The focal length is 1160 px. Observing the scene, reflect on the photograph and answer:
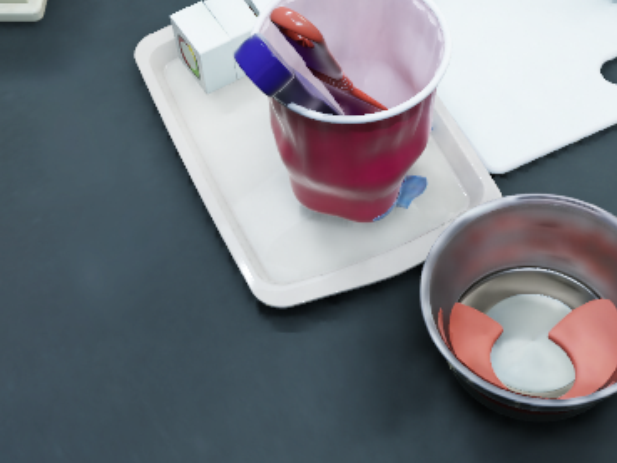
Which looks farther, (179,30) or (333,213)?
(179,30)

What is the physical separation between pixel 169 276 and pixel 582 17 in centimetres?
30.5

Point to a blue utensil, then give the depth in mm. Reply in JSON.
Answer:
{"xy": [286, 91], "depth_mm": 540}

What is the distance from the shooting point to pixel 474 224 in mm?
597

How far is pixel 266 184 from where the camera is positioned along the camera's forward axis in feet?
2.18

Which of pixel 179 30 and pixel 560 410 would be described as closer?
pixel 560 410

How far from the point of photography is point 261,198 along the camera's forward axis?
2.167 ft

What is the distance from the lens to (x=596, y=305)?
0.60 metres

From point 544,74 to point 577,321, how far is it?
173 millimetres

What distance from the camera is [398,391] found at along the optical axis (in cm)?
59.1

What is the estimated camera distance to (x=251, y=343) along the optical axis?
0.61m

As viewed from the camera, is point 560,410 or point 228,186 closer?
point 560,410

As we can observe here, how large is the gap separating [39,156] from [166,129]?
0.08 meters

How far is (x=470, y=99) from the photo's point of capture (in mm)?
690

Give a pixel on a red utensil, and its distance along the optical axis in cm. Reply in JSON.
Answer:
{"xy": [318, 49], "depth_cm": 49.2}

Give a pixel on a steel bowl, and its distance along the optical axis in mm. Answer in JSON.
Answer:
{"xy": [499, 261], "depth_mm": 615}

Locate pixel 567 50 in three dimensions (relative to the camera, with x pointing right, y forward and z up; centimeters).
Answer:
(15.8, 70.8, 11.0)

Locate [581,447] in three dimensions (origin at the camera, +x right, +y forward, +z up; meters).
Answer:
(0.135, 0.569, -0.107)

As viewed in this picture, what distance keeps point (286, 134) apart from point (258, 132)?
0.10 m

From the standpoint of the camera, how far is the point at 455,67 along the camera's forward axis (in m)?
0.70
